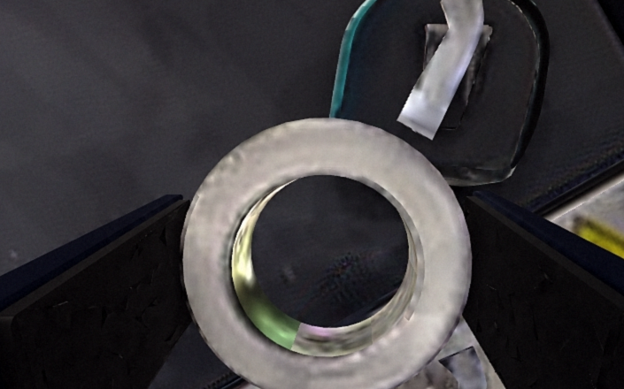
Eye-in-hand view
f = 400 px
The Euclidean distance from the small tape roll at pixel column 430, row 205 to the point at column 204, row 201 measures 1.7 inches.
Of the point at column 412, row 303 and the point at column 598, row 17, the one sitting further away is the point at column 598, row 17.
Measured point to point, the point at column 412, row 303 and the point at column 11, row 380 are 2.4 inches apart.
